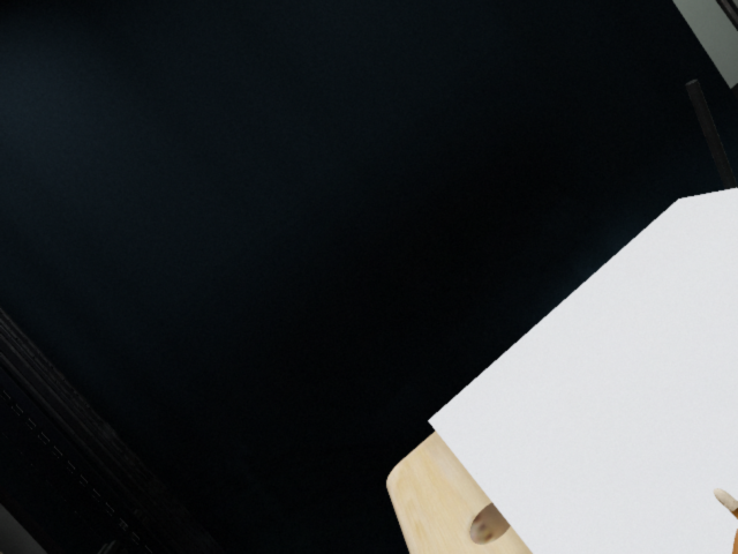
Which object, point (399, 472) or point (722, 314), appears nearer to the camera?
point (722, 314)

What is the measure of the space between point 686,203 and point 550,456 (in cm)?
48.2

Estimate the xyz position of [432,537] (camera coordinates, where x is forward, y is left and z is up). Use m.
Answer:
(0.523, -0.066, -0.267)

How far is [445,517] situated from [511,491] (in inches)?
4.15

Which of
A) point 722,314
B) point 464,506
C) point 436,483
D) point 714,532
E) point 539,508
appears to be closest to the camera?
point 714,532

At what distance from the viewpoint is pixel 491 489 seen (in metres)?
0.486

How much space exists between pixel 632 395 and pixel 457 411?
0.878 ft

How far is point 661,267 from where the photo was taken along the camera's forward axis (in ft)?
2.057

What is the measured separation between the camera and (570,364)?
58.3 centimetres

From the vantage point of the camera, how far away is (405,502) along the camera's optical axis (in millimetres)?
621

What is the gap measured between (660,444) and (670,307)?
7.96 inches

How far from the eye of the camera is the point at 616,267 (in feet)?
2.368

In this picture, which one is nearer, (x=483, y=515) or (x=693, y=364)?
(x=693, y=364)

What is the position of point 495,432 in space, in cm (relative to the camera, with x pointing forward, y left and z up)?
(57.1, -14.1, -17.4)

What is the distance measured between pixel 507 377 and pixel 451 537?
0.748 feet

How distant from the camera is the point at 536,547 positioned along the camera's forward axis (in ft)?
1.265

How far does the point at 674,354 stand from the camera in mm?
466

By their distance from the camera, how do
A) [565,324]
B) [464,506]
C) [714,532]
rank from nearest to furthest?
[714,532]
[464,506]
[565,324]

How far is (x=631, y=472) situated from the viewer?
0.383m

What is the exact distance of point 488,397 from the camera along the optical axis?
65.6 centimetres

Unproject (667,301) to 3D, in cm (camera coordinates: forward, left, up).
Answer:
(55.1, -32.2, -2.7)

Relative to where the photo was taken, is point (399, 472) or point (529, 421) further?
point (399, 472)

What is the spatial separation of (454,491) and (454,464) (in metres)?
0.051
